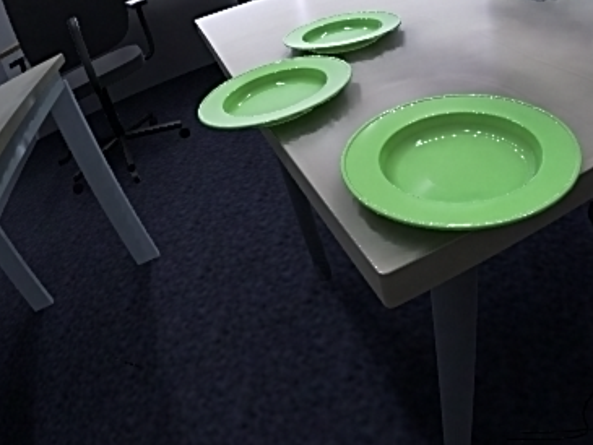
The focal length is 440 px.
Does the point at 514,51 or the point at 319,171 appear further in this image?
the point at 514,51

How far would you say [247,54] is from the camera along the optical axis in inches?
19.49

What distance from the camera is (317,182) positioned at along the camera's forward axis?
9.92 inches

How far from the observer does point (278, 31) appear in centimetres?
54.7

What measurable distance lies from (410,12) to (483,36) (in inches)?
5.74

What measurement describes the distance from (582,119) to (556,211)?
79 mm

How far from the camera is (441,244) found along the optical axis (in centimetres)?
19.0

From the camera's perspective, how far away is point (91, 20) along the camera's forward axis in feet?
4.947

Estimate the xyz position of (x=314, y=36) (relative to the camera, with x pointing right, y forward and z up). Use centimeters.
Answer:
(1.4, 46.6, 20.7)

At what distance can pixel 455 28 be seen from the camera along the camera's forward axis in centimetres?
41.2

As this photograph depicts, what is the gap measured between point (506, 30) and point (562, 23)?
7.1 centimetres

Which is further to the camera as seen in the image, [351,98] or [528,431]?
[528,431]

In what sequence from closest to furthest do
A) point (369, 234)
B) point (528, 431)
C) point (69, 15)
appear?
point (369, 234) < point (528, 431) < point (69, 15)

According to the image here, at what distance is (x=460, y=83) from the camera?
1.008ft

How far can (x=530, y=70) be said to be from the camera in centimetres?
30.1

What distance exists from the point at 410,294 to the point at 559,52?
10.98 inches

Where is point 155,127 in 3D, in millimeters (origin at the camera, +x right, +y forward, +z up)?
(-689, 2031, 442)
